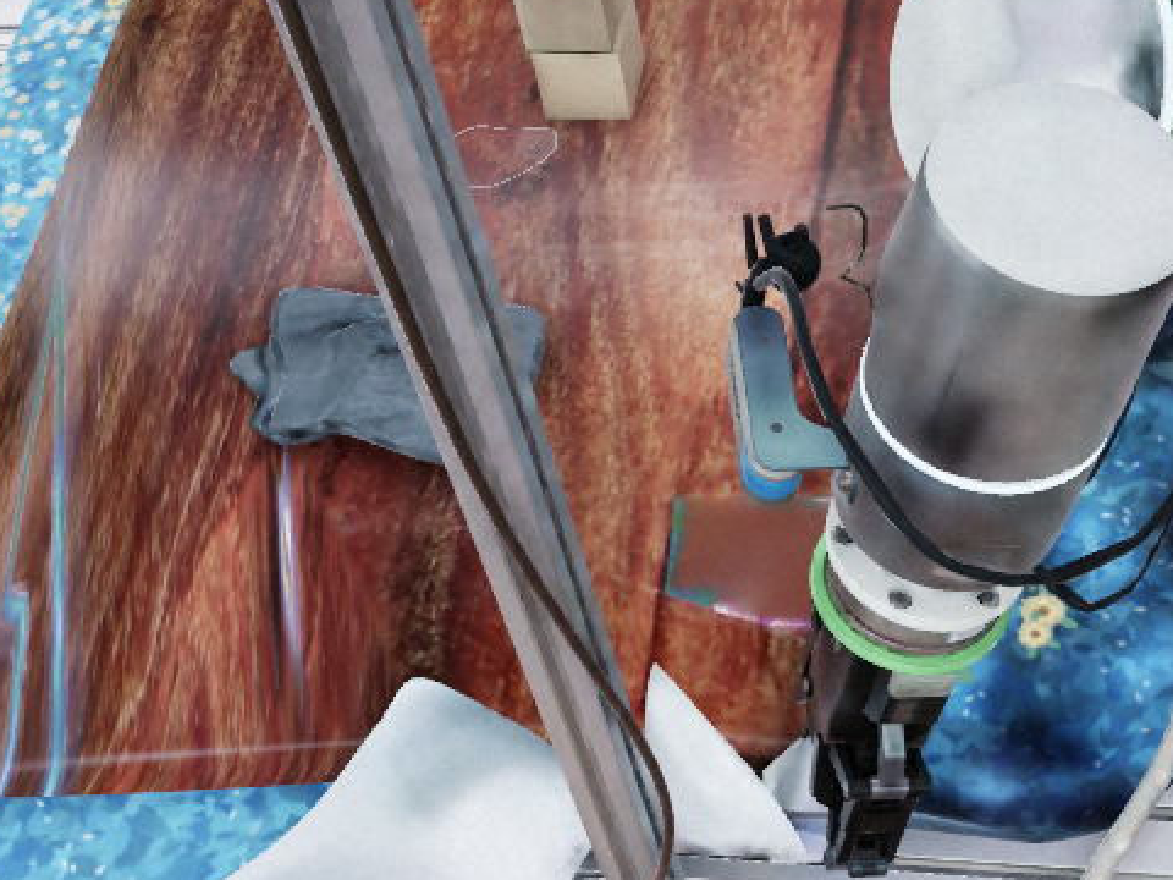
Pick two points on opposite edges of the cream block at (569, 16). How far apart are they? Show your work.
True span ≈ 7.2 cm
Edges: (520, 26), (625, 6)
Span in the image = √((625 - 520)² + (26 - 6)²) = 107 px
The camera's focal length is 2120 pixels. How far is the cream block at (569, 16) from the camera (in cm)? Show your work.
Distance = focal length · true span / span in the image = 2120 · 7.2 / 107 = 142.7 cm
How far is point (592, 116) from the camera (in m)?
1.451
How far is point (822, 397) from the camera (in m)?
0.775
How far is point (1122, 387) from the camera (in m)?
0.766
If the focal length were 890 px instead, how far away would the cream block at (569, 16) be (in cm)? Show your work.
Distance = focal length · true span / span in the image = 890 · 7.2 / 107 = 59.9 cm
